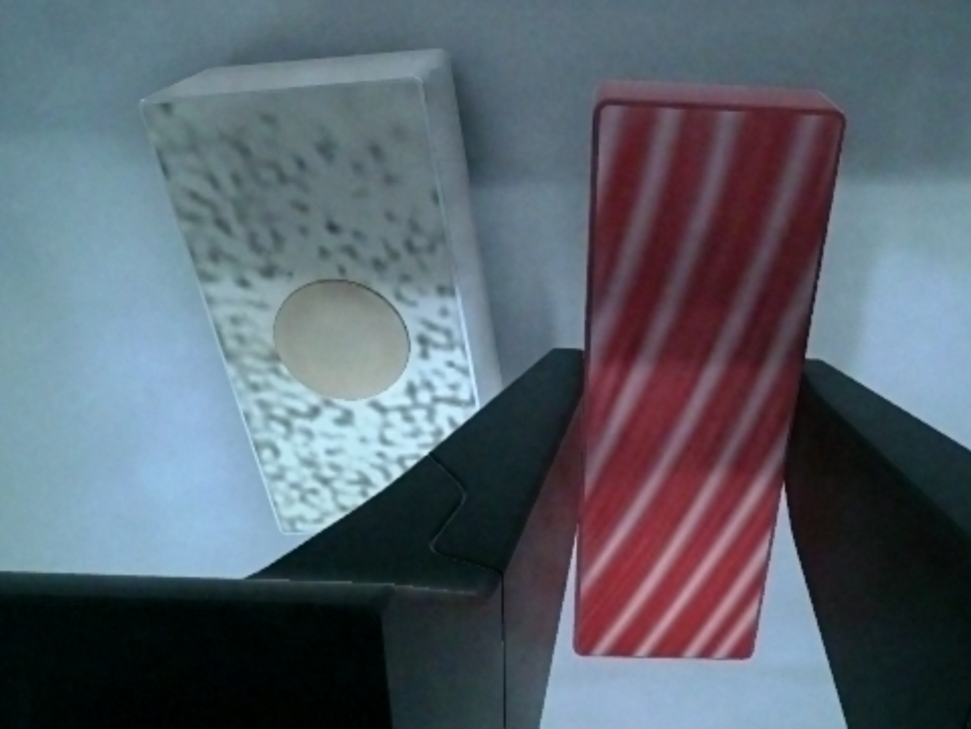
How far does the TCP still need to travel forward to reach the level of the white speckled block? Report lengths in centimeters. Roughly is fine. Say it as you would aloud.
two centimetres
Q: in the gripper's own frame, how should the end effector translate to align with the white speckled block? Report lengths in centimeters. Roughly is fine. Say it as you would aloud.
left four centimetres, up zero centimetres
